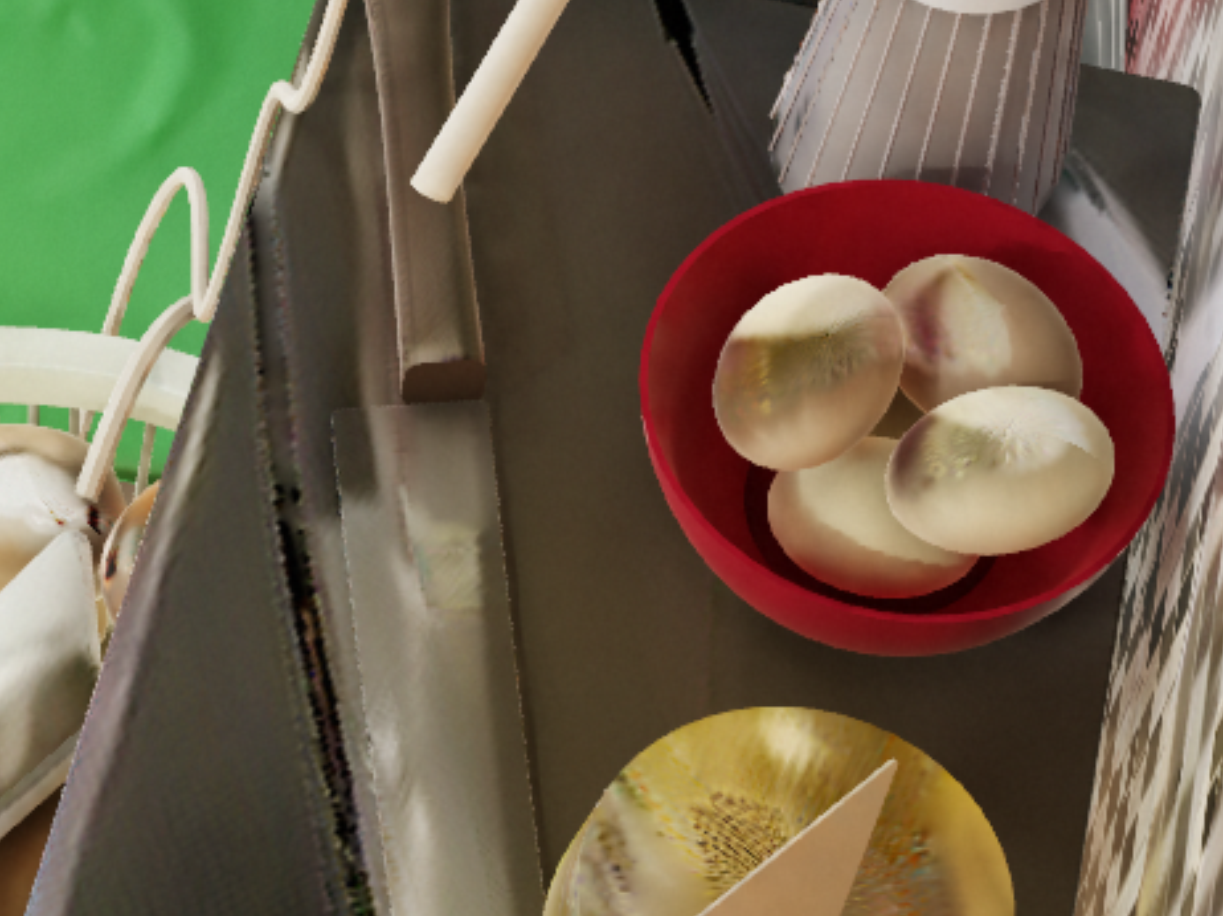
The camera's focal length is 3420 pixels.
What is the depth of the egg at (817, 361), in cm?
82.3
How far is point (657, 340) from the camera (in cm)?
83.8
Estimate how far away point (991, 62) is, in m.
0.852
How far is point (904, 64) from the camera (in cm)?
85.7
